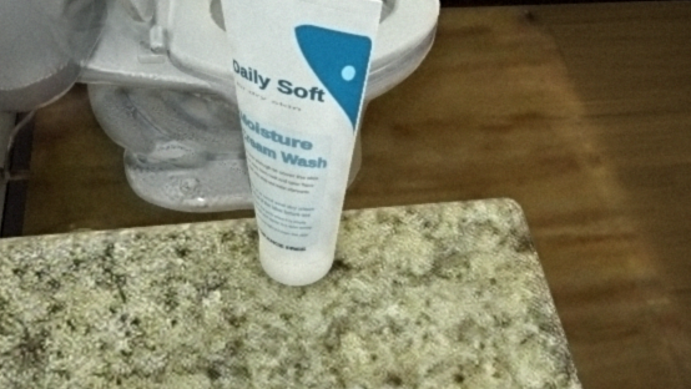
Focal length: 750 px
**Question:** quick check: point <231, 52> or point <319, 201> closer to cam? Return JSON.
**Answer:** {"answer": "point <231, 52>"}

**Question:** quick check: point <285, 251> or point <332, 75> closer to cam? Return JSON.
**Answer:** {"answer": "point <332, 75>"}

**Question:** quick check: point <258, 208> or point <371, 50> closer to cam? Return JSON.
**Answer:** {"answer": "point <371, 50>"}

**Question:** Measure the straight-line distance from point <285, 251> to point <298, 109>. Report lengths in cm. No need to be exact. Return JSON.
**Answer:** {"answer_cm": 10}

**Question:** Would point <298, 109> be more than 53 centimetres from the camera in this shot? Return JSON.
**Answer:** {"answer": false}

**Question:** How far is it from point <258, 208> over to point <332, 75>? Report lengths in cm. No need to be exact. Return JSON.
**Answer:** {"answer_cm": 10}

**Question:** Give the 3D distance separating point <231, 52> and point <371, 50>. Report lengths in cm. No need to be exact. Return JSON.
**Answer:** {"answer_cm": 6}

